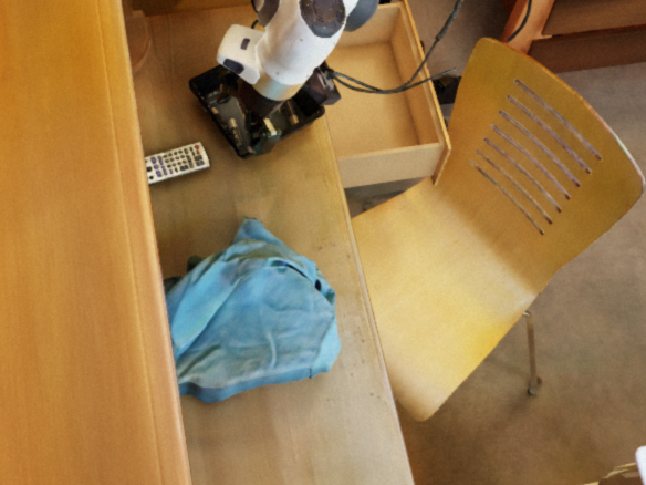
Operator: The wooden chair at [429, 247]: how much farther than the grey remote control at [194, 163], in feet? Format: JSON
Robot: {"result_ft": 1.3}
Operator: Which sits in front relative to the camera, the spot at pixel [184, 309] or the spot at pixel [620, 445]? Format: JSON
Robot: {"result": "spot at pixel [184, 309]"}
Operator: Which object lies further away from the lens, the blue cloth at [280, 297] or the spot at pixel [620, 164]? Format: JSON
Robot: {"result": "spot at pixel [620, 164]"}
